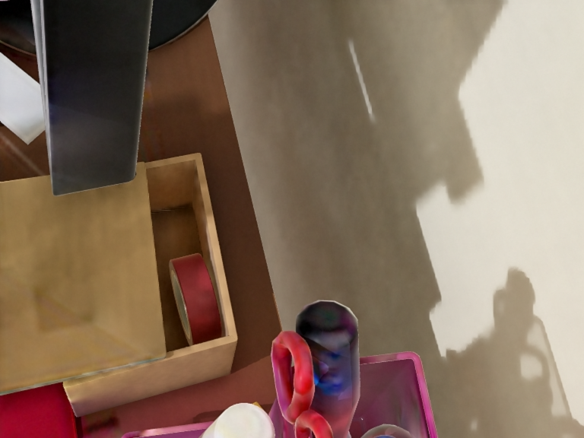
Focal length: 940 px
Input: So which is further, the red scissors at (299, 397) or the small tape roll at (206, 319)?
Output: small tape roll
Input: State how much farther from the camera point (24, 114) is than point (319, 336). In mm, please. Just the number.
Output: 135
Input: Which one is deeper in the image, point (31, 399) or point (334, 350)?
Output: point (31, 399)
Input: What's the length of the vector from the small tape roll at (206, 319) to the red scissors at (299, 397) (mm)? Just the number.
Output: 103
